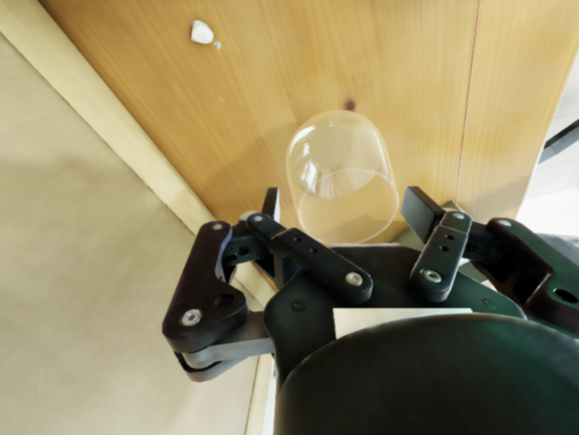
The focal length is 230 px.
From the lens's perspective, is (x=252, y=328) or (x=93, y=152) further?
(x=93, y=152)

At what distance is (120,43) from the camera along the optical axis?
19.1 centimetres

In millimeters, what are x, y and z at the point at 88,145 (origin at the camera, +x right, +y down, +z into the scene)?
(-159, -56, 188)

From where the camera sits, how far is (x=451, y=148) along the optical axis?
0.238 metres

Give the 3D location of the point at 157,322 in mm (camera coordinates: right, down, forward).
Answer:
(-118, 95, 210)

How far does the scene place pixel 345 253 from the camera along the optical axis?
9.3cm

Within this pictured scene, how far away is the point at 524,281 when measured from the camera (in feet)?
0.299

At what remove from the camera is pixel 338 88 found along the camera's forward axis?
0.205m

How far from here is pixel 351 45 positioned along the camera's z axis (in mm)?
185

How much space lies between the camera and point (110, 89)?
0.697 ft

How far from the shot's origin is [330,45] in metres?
0.185

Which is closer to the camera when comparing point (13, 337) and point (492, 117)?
point (13, 337)

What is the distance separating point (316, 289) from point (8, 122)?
213mm

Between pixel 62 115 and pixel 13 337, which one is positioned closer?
pixel 13 337

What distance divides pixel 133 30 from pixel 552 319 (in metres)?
0.296

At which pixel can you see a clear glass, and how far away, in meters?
[323,192], 0.246 meters

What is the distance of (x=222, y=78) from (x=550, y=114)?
0.313 meters

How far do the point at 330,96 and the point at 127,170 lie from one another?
19.8 cm
